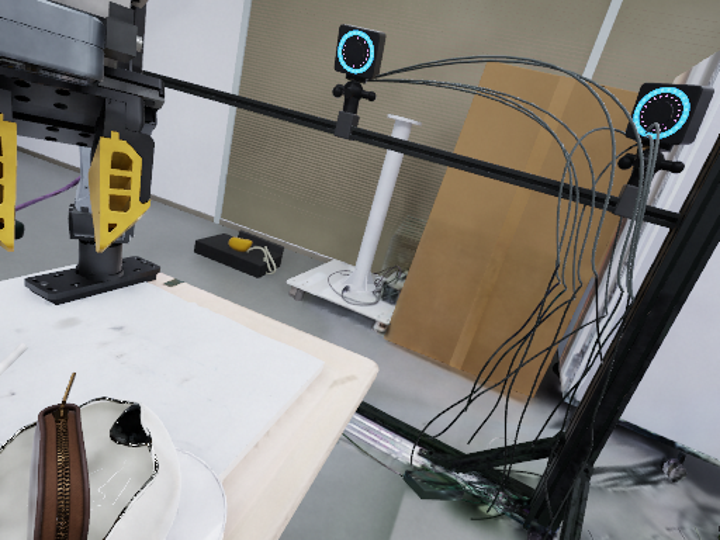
* **farther from viewpoint the brown zippered coin purse at (65, 480) vs the surface at (488, 175):** The surface at (488, 175)
* **Distance (the surface at (47, 528), the surface at (416, 280)):** 6.1 feet
* **the surface at (281, 111) z distance from camera:** 4.5 feet
* **depth at the surface at (416, 280):** 6.6 feet
* **nearer the camera, the surface at (454, 359) or the surface at (619, 408):** The surface at (619, 408)
* **farther of the surface at (587, 111) and the surface at (47, 528):** The surface at (587, 111)
* **3D distance between the surface at (454, 359) and the brown zippered coin purse at (65, 480):** 6.4 feet
